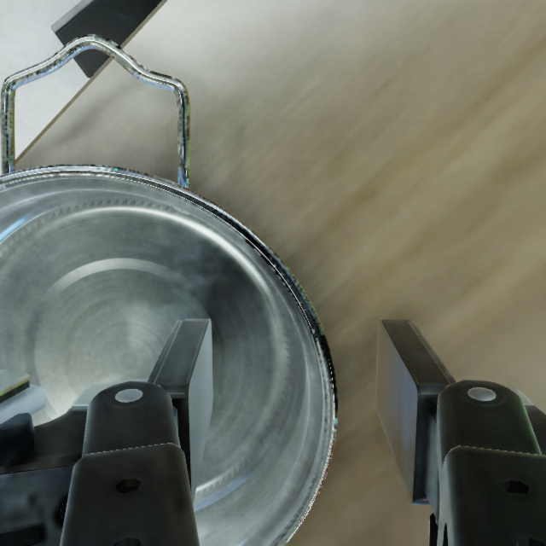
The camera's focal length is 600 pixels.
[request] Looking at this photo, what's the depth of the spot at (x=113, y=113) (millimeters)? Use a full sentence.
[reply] The spot at (x=113, y=113) appears at a camera distance of 140 millimeters.
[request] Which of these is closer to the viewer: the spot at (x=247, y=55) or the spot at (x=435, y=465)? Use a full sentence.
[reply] Comparing the spot at (x=247, y=55) with the spot at (x=435, y=465), the nearer to the camera is the spot at (x=435, y=465).
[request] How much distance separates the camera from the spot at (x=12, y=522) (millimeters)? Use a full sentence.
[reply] Relative to the camera, the spot at (x=12, y=522) sits at a depth of 81 millimeters.
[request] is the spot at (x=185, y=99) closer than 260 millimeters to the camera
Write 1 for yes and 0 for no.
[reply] 1
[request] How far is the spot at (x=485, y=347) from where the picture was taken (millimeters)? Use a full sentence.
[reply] The estimated depth of the spot at (x=485, y=347) from the camera is 152 millimeters.
